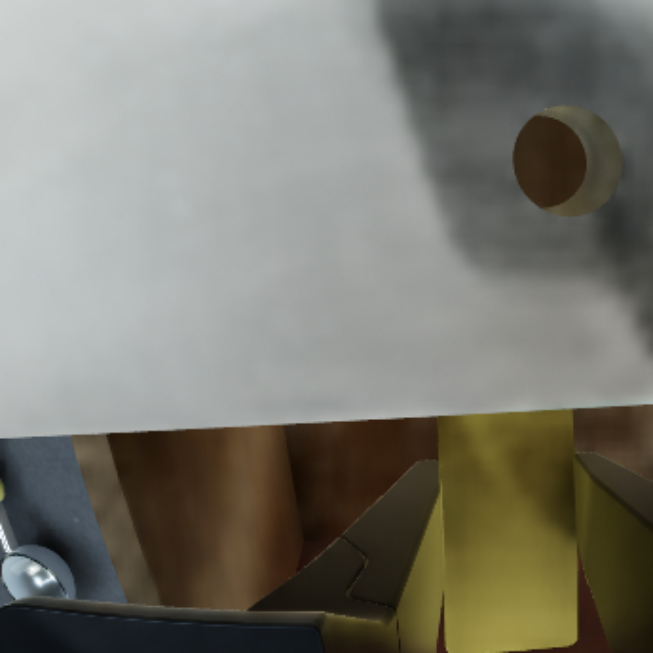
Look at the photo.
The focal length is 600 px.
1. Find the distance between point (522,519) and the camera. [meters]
0.097 metres.
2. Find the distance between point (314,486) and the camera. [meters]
0.158 metres.
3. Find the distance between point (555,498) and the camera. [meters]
0.097 metres.
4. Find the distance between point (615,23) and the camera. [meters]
0.037 metres.
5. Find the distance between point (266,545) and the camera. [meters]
0.126 metres.
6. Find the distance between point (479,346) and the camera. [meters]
0.045 metres.
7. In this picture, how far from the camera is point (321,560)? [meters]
0.066 metres.
